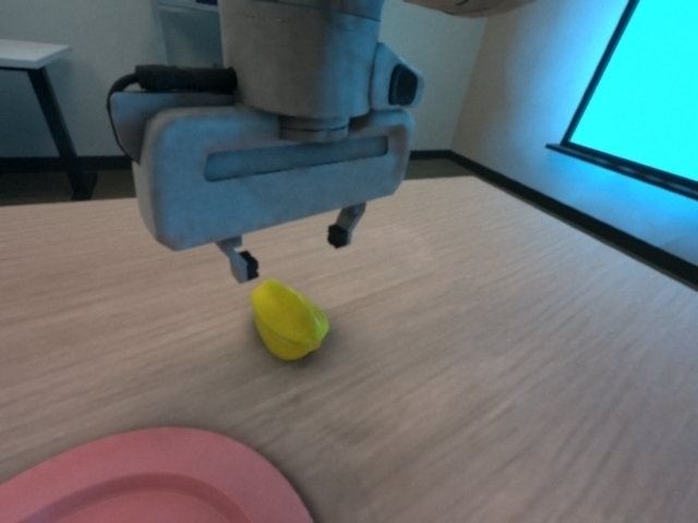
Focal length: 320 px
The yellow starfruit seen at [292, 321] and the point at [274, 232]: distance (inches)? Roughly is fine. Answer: 10
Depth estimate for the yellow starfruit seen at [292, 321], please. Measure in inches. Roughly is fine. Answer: 12
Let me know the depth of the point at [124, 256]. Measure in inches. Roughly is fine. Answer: 16
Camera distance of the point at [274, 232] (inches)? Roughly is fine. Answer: 20
